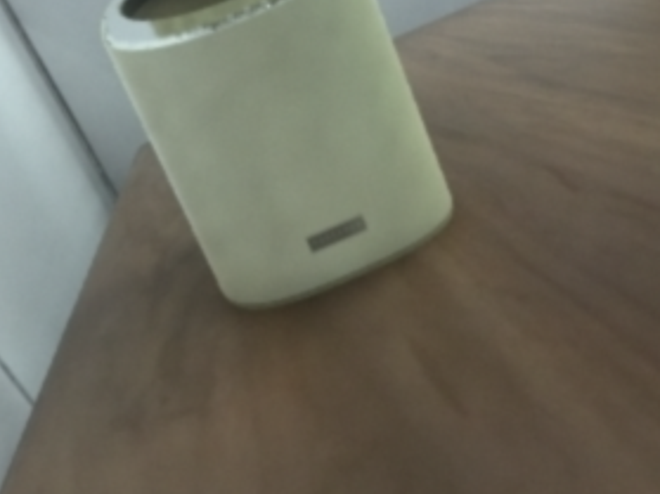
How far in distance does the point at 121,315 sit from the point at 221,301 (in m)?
0.07

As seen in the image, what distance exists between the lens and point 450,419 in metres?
0.17

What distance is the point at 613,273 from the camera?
0.19 metres

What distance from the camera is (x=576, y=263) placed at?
0.670 ft

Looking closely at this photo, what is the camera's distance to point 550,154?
276 mm

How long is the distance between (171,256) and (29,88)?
14.07 inches

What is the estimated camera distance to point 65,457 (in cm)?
21.1

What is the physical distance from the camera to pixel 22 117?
1.594 feet

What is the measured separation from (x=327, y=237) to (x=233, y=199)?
0.04 m

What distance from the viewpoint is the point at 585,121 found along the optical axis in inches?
11.50

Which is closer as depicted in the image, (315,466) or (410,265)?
(315,466)

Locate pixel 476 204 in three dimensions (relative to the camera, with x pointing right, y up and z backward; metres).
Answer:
(0.072, 0.024, -0.260)

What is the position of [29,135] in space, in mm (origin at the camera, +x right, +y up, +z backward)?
(-308, 116, -487)

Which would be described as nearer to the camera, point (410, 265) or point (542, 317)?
point (542, 317)

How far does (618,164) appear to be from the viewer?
0.813 feet

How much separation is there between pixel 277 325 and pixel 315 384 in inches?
1.71
